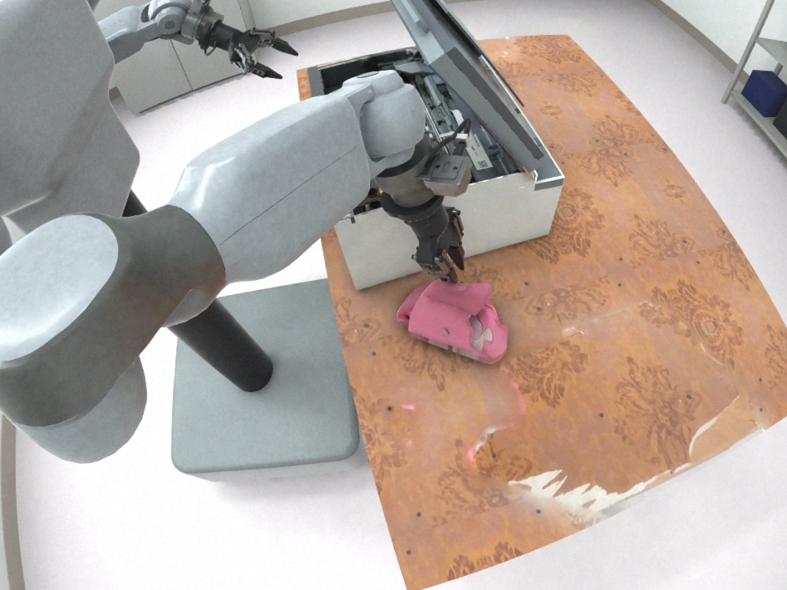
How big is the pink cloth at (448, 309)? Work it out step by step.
Real size ≈ 17.9 cm
Edge pixels: (409, 295), (507, 330)
Size in the image = √((507 − 409)² + (330 − 295)²) = 104 px
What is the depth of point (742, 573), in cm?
117.0
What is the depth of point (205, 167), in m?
0.245
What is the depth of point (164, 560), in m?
1.188
